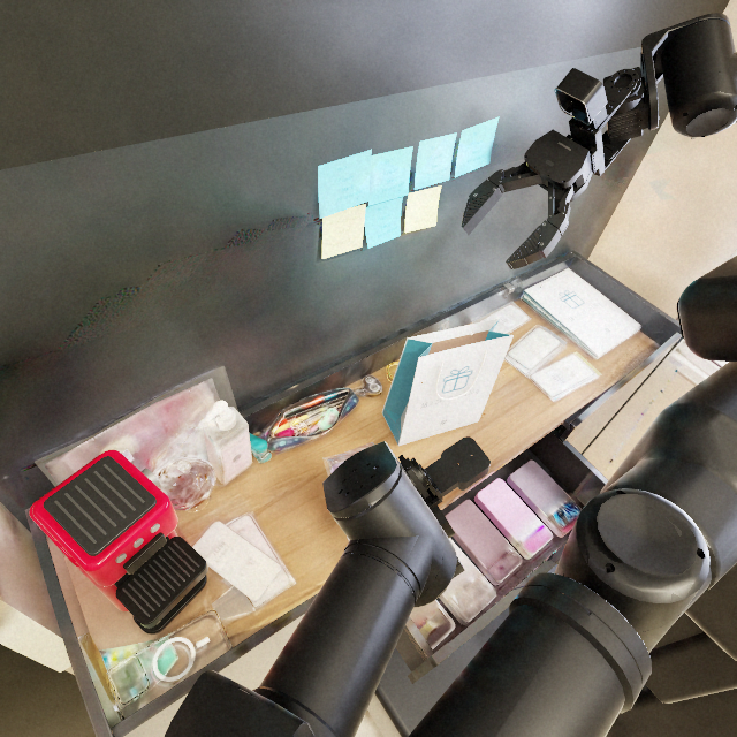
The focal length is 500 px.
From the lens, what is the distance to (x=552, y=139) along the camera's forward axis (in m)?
0.67

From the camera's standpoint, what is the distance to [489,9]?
65.7 centimetres

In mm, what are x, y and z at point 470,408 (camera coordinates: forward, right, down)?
(969, 198, 77)

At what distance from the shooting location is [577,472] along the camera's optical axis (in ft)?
3.52

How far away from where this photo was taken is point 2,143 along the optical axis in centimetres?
43.9

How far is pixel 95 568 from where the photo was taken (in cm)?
52.3

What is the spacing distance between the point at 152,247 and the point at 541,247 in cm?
49.6

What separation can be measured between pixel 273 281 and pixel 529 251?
372 millimetres

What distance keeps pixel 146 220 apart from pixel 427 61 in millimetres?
413

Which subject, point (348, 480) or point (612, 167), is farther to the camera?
point (612, 167)

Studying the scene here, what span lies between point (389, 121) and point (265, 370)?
0.46 m

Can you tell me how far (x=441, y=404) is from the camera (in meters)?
0.92

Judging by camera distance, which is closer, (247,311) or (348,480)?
(348,480)

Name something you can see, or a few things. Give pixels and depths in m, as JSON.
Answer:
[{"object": "red machine", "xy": [129, 530], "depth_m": 0.549}, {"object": "pink phone case", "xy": [503, 500], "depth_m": 1.056}, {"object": "navy pencil case", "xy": [297, 440], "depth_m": 0.924}, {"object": "flat paper bag", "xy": [600, 326], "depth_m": 1.229}]

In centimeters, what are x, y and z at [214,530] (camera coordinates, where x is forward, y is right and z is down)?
(81.8, -25.2, 26.5)

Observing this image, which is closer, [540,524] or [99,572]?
[99,572]

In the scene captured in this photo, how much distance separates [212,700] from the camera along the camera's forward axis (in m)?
0.30

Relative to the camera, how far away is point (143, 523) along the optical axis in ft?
1.82
